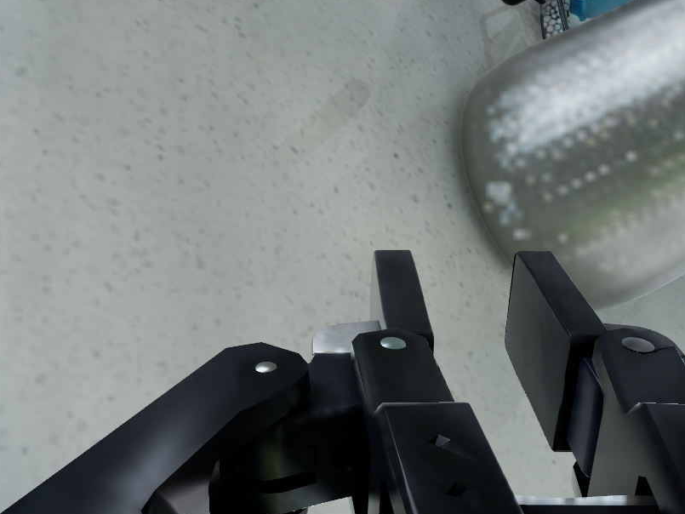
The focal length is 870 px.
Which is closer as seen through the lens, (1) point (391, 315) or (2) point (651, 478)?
(2) point (651, 478)

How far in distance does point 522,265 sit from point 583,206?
27.9 centimetres

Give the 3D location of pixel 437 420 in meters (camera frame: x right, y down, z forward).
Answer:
(0.011, 0.019, 0.100)

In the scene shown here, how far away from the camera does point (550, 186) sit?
0.433m

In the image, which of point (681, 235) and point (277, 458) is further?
point (681, 235)

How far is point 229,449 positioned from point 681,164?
13.65 inches

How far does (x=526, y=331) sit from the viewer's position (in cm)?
16.0

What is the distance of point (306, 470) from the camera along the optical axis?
0.400ft

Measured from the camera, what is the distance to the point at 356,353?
0.405 ft

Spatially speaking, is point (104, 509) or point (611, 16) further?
point (611, 16)

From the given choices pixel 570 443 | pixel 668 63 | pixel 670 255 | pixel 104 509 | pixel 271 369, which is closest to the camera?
pixel 104 509

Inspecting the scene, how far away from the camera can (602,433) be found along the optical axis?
0.121 metres

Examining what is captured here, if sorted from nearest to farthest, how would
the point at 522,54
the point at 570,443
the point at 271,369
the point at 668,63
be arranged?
the point at 271,369 → the point at 570,443 → the point at 668,63 → the point at 522,54

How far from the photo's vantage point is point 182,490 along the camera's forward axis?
99 millimetres

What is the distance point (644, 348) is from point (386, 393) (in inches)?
1.57

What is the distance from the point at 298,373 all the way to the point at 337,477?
0.018 meters

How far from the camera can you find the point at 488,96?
18.39 inches

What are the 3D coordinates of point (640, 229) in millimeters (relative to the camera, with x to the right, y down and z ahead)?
(144, -13, 426)

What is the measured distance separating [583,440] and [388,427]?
0.154ft

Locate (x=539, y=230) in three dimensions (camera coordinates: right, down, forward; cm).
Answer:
(9.9, -1.3, 44.3)

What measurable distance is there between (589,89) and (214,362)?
13.63 inches

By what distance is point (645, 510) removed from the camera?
9.8cm

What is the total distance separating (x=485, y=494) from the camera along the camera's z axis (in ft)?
0.288
